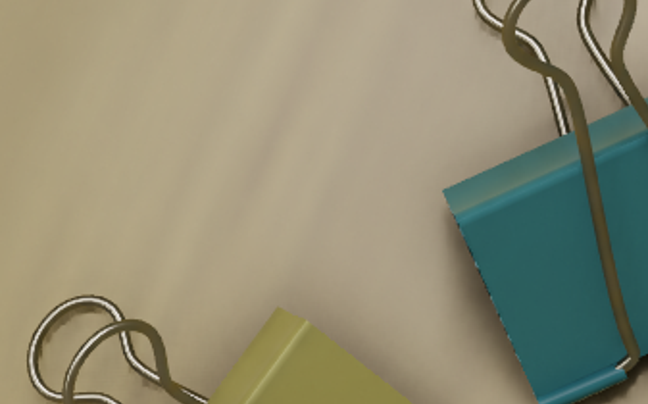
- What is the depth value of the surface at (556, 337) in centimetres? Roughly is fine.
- roughly 45cm
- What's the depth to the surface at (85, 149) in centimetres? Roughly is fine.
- roughly 47cm
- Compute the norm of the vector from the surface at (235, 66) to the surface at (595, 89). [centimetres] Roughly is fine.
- roughly 5cm
